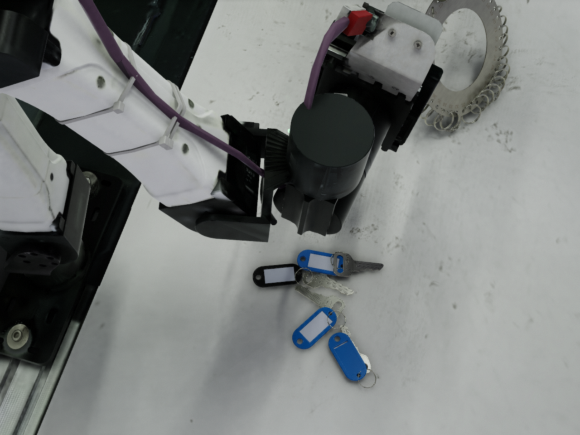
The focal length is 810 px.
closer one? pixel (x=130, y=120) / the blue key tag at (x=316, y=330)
Pixel (x=130, y=120) is nearer.
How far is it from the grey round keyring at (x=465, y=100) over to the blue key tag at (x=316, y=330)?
I get 11.8 in.
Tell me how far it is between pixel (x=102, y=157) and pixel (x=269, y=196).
roughly 12.9 in
